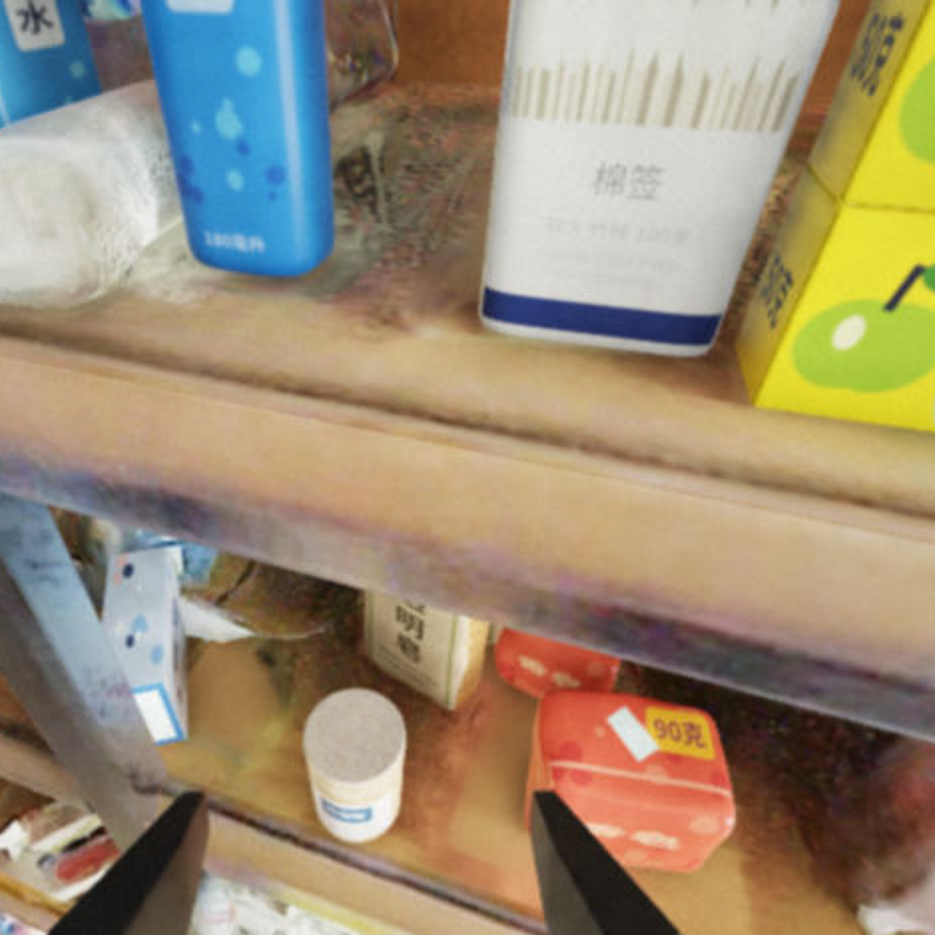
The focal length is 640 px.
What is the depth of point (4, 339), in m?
0.159
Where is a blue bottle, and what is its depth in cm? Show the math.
Position in the image: (278, 216)
Edges: (167, 141), (330, 133)
Apparent size = sqrt((330 - 167)**2 + (141 - 133)**2) = 163 px
True size ~ 4.3 cm
Depth = focal length * true size / apparent size = 640 * 4.3 / 163 = 16.9 cm
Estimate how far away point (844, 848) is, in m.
0.301
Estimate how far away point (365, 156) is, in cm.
29.5
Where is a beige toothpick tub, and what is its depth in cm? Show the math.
Position in the image: (355, 822)
Edges: (317, 808), (400, 801)
Apparent size = sqrt((400 - 317)**2 + (808 - 801)**2) = 83 px
True size ~ 4.2 cm
Depth = focal length * true size / apparent size = 640 * 4.2 / 83 = 32.4 cm
